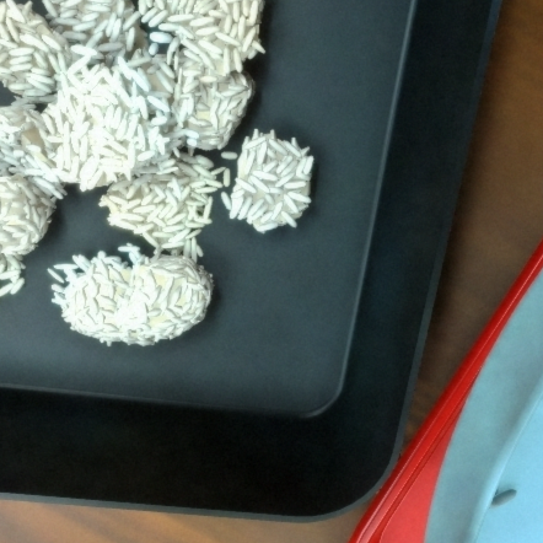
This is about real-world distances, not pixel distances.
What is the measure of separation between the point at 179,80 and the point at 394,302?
84mm

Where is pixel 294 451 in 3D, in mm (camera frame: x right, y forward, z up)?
(7, 206, -56)

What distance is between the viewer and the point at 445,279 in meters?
0.212

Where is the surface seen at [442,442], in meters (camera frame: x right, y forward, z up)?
(0.059, 0.223, -0.059)

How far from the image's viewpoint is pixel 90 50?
0.566 ft

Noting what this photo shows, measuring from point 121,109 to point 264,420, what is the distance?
4.21 inches

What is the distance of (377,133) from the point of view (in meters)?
0.196

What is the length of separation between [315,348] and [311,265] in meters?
0.028

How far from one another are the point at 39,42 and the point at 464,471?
14.7cm

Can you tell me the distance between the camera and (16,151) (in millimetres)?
180

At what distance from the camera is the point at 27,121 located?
176 millimetres

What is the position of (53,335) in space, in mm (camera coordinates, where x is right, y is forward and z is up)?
(-67, 210, -20)

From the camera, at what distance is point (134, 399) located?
0.217 metres

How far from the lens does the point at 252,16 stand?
17.5cm

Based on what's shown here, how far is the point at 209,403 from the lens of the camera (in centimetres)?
21.8

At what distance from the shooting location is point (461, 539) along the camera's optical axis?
0.089m
